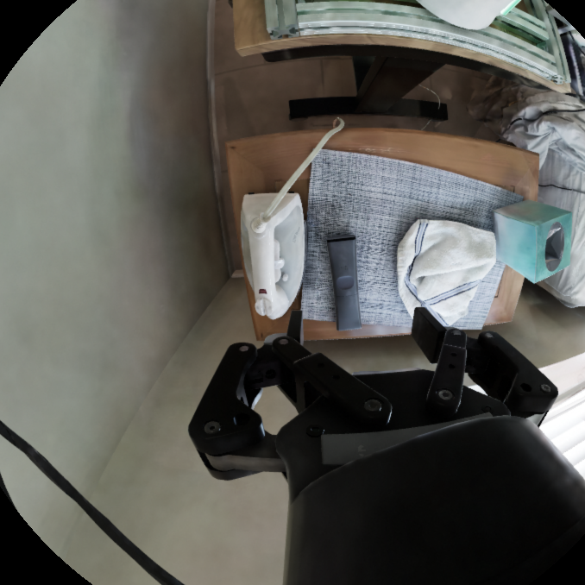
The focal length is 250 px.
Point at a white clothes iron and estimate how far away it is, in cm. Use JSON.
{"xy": [286, 266], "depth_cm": 42.8}
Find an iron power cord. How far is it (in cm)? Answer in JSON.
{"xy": [265, 215], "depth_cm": 28.0}
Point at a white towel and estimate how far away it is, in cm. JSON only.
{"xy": [437, 261], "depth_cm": 43.1}
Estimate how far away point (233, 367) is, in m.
0.097
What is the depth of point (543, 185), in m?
0.508
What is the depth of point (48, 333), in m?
0.246
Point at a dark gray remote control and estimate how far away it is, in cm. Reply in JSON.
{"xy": [342, 256], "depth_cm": 43.5}
